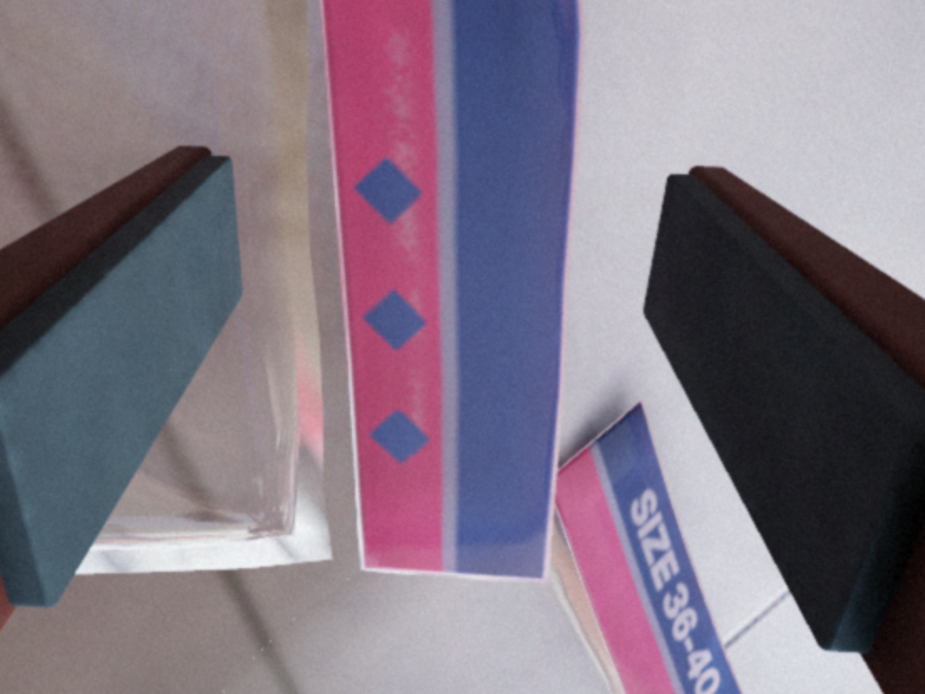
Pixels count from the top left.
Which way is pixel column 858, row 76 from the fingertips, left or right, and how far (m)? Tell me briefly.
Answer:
My estimate is 0.138 metres right.
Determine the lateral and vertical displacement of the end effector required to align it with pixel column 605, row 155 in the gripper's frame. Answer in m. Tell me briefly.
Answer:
Shift 0.044 metres right and 0.016 metres down.
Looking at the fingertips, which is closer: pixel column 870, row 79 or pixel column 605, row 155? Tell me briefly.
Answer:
Pixel column 605, row 155.
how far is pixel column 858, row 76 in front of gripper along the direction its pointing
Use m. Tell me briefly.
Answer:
Pixel column 858, row 76 is 0.179 metres ahead.
